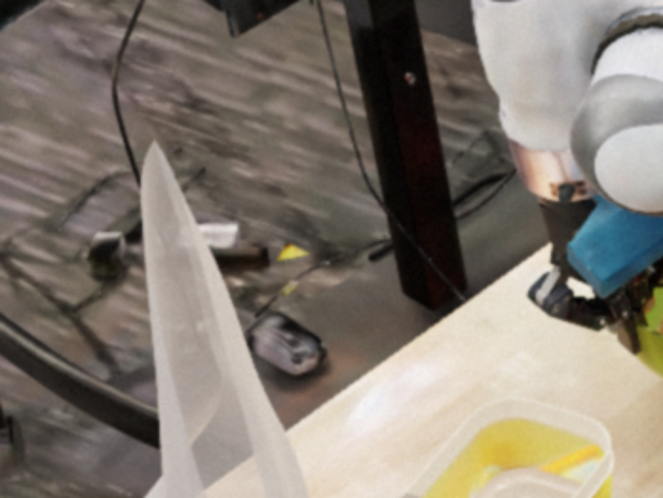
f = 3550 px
farther target (the surface at [614, 25], the surface at [405, 369]): The surface at [405, 369].
Euclidean distance the surface at [614, 25] to the surface at [515, 343]: 0.45 m.
direct distance the surface at [529, 130]–the surface at [489, 464]: 0.31 m.
depth of the surface at [529, 130]: 2.32 m.
the surface at [587, 265] observed depth: 2.30 m.
the surface at [515, 343] distance from lens: 2.66 m.
the surface at [489, 464] z-depth: 2.53 m.
